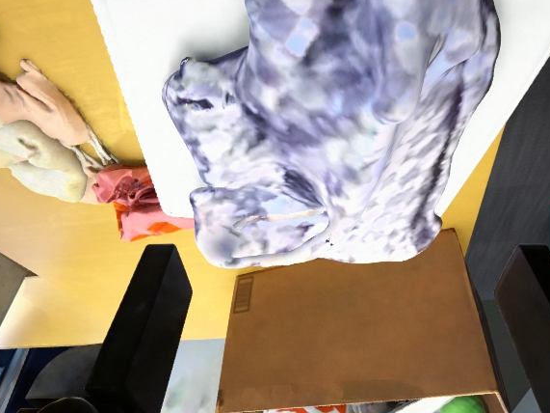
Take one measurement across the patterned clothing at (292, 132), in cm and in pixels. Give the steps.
Physical span ≈ 18.8 cm
Opposite edges: (178, 132), (463, 132)
Span in the image = 463 - 178 = 285 px
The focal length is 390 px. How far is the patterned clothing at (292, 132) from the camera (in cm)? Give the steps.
Distance from the camera = focal length * physical span / span in the image = 390 * 18.8 / 285 = 25.7 cm
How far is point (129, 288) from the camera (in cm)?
8.6
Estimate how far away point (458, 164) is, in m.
0.314
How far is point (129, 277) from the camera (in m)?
0.851
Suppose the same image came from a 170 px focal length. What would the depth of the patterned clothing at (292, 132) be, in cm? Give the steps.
Distance from the camera = focal length * physical span / span in the image = 170 * 18.8 / 285 = 11.2 cm
